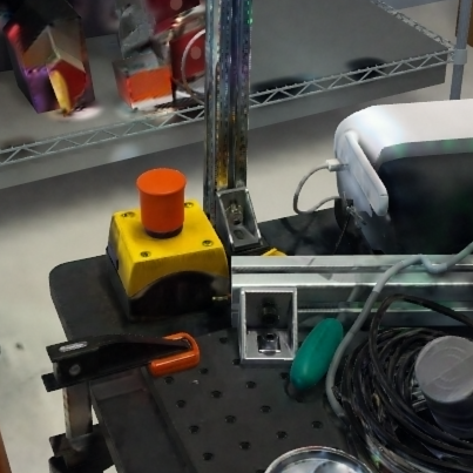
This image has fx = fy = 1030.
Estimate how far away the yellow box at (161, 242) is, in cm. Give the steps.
Real size ≈ 11.3 cm
Edge pixels: (146, 172), (178, 315)
Apparent size = √((178 - 146)² + (315 - 172)²) = 147 px
Depth = focal length × real size / apparent size = 1030 × 11.3 / 147 = 79.2 cm
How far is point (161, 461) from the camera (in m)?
0.658
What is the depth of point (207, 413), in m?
0.681
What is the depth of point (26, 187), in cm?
227.5
